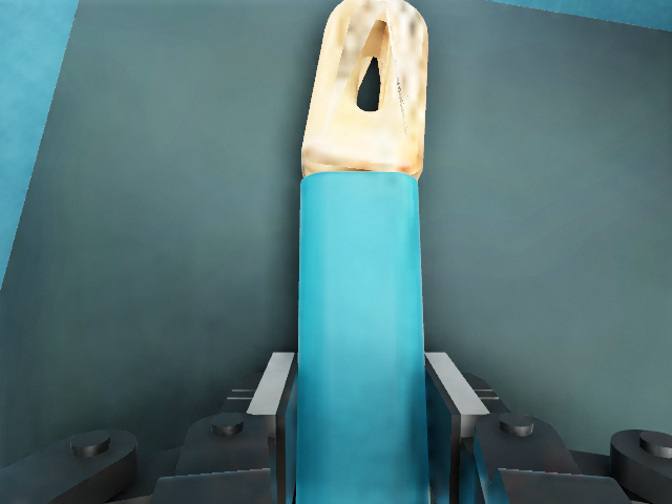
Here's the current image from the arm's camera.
Which is nearest the camera out of pixel (308,235) and pixel (243,26)? pixel (308,235)
Can you tell how far pixel (155,164) is from the camera? Report lengths in cm. 13.8 cm
Where along the depth axis is pixel (407,413), counting from the camera? Report lengths in cm. 10.1 cm
Could you tell me how far apart pixel (243,26) and pixel (407,413) really are? Report lengths in cm. 11.4 cm
How far is pixel (641,228) from me, looking through this camera? Report lengths in cm. 13.6 cm
What's the depth of pixel (604,38) in this frame? Report lengths in cm. 14.4 cm
Estimate the distance between the camera and pixel (381,109). Report lengths in cm. 11.8 cm
how far between pixel (604,38) and pixel (381,109)
Report lengths in cm. 7.7 cm
